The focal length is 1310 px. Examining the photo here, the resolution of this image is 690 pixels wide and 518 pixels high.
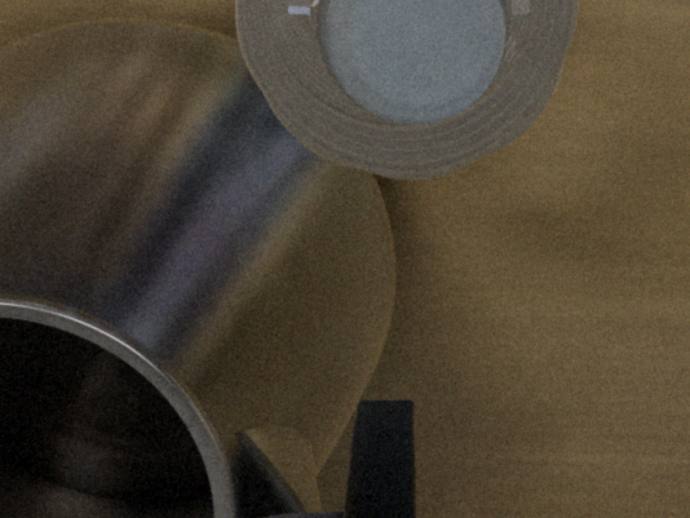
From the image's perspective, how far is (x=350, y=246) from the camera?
32.0 centimetres

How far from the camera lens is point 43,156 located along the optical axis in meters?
0.266

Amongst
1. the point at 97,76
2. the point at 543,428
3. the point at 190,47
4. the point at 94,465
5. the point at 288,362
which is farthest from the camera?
the point at 543,428

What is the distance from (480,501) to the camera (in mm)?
426

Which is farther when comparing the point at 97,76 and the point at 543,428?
the point at 543,428

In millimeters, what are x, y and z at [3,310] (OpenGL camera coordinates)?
(-56, -9, -219)

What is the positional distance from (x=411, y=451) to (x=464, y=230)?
0.259 meters

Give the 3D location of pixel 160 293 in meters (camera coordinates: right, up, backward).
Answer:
(-0.033, -0.006, -0.236)

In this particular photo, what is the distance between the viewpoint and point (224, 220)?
268 mm

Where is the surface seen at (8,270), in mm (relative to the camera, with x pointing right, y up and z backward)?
(-57, -2, -227)

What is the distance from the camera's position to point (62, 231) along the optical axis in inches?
9.43

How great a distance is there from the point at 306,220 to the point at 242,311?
0.171 ft

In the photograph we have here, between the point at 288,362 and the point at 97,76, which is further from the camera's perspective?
the point at 97,76

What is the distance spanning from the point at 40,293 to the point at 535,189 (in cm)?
20.9

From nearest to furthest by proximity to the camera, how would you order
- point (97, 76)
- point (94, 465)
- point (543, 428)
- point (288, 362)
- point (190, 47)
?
point (288, 362), point (97, 76), point (190, 47), point (94, 465), point (543, 428)

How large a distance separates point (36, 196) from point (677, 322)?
0.230m

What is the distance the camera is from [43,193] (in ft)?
0.825

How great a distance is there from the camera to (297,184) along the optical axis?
306 millimetres

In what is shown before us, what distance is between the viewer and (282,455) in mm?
244

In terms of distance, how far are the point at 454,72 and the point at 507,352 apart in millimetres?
226

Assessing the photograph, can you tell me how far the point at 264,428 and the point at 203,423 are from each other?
2.3cm

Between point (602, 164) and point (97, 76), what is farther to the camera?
point (602, 164)

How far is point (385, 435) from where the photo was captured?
0.492 feet
